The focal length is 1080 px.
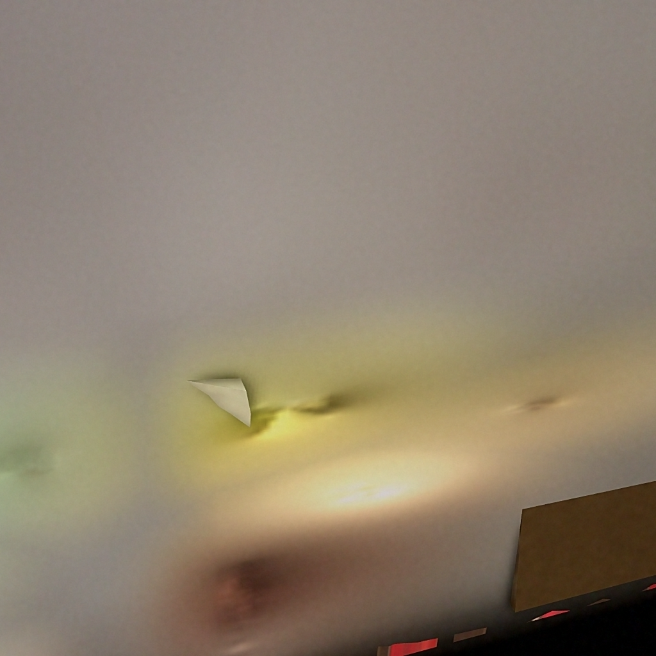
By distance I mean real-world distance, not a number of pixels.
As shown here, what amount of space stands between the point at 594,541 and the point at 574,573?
0.032m

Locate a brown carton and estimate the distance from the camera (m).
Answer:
(623,531), 0.870 m

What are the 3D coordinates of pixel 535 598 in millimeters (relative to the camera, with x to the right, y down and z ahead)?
(167, 217, 870)

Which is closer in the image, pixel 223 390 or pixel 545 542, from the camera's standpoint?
pixel 223 390

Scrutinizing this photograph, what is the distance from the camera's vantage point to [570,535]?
84.9 cm

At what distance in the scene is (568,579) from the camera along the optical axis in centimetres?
87.4

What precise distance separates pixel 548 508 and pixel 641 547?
116mm

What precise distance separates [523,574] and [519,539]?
3.7 cm

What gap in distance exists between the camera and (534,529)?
83.1 centimetres

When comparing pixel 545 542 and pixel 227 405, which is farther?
pixel 545 542

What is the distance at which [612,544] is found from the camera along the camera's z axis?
873 mm

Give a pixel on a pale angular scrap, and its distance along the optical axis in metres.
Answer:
(230, 395), 0.650 metres

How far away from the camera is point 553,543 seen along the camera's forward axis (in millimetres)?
847

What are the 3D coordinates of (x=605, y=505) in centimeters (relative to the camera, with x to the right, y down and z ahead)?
(21.7, 13.9, 84.8)

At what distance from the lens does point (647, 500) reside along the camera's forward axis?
863mm

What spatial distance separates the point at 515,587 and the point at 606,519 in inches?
3.53

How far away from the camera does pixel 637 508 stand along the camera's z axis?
0.863 m

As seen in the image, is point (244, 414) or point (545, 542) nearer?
point (244, 414)

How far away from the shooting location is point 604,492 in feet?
2.758
